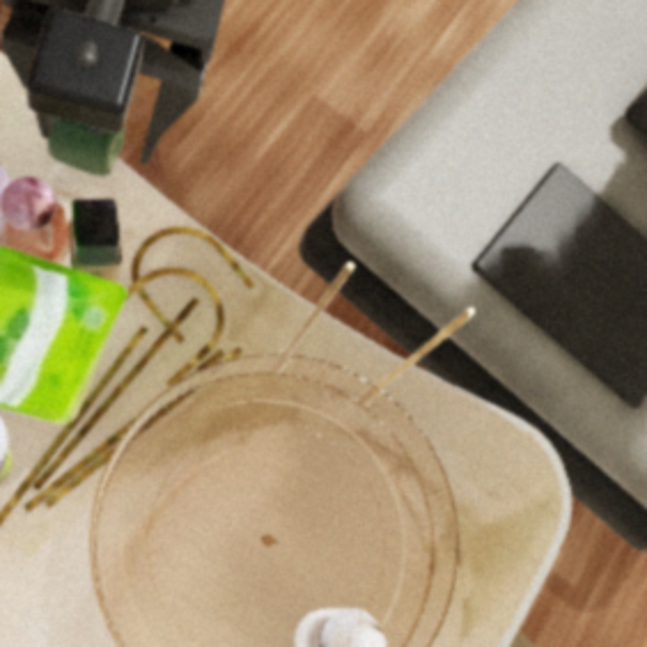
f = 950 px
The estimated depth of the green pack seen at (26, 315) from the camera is 0.581 metres.
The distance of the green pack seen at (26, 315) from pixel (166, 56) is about 0.195 metres.
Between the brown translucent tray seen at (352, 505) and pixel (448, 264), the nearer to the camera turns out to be the brown translucent tray seen at (352, 505).
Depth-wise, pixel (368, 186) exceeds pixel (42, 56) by 0.469 metres.
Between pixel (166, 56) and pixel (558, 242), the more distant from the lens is pixel (558, 242).
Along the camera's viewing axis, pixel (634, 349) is 0.869 metres out.
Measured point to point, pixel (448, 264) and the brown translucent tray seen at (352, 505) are 0.282 metres apart.
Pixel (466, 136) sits 0.904 metres from the camera.
